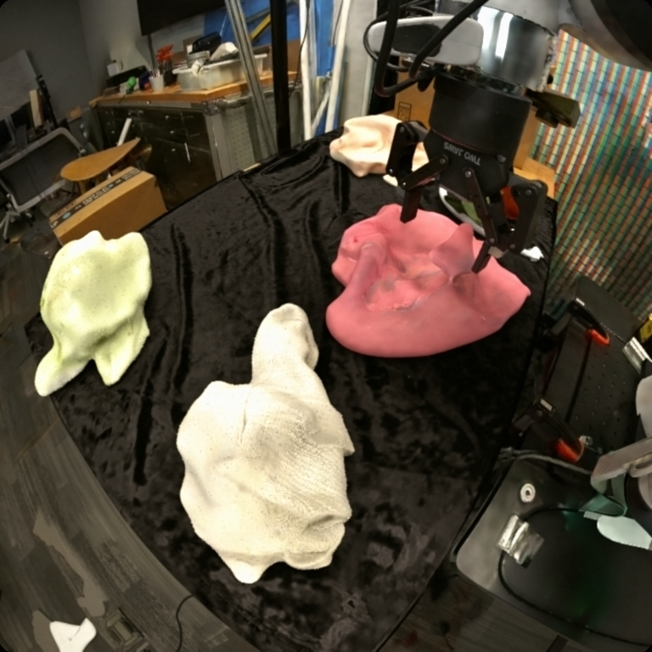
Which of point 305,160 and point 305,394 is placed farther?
point 305,160

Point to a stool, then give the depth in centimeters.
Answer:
(76, 171), 96.5 centimeters

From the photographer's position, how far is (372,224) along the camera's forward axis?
39.3 cm

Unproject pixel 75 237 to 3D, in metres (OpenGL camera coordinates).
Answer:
(-0.687, 0.243, -0.644)

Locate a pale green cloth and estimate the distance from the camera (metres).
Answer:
(101, 305), 0.269 metres

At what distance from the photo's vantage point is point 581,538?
222 mm

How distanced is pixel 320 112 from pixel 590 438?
5.531 ft

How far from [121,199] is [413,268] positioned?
813 millimetres

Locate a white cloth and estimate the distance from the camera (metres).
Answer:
[290,477], 0.191 metres

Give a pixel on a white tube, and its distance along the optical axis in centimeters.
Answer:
(330,109), 107.8 centimeters

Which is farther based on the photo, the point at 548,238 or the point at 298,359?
the point at 548,238

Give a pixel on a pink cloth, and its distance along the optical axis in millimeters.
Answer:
(433, 255), 306 millimeters

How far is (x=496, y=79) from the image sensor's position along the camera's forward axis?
13.6cm

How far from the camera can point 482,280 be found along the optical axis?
1.181 ft

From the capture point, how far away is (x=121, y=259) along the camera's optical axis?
0.300 meters

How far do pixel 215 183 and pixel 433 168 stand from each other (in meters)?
0.462

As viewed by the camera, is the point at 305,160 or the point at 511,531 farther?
the point at 305,160

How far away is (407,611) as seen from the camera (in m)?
0.173

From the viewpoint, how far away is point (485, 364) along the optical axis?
1.022 feet

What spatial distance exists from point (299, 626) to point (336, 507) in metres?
0.115

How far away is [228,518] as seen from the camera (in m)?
0.177

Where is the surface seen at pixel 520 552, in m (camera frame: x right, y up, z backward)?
(0.206, -0.239, -0.225)
